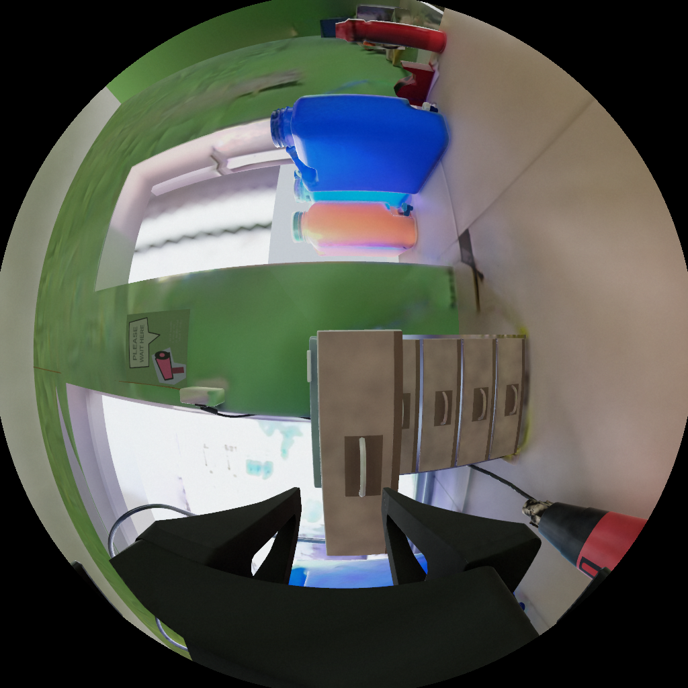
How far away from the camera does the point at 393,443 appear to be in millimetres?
130

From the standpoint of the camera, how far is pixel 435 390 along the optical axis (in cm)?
26.0

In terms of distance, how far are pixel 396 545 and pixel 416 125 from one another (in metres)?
0.655

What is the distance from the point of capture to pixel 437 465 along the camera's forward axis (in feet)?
0.844

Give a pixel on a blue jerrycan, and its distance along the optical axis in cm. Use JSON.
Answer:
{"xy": [368, 148], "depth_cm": 43.7}

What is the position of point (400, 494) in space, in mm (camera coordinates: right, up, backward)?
(22, -59, -81)

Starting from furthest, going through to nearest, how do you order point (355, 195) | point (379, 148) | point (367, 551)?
1. point (355, 195)
2. point (379, 148)
3. point (367, 551)

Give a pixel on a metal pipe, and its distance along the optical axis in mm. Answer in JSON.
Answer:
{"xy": [143, 506], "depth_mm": 349}

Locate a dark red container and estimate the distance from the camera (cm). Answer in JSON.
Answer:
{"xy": [403, 87], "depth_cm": 39.9}

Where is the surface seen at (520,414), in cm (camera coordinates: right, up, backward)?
(24.0, -9.5, -25.9)

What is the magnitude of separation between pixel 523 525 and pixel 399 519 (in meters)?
0.045

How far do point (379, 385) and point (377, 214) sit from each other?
0.749 meters

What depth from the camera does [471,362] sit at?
10.26 inches

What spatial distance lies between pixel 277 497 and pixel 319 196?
867mm

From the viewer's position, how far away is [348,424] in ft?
0.429

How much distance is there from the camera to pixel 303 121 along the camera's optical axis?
1.198 feet

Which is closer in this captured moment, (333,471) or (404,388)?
(333,471)

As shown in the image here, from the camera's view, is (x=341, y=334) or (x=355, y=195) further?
(x=355, y=195)

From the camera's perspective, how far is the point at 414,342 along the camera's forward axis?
0.855ft

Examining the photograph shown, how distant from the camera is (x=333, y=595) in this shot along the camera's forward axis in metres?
0.022
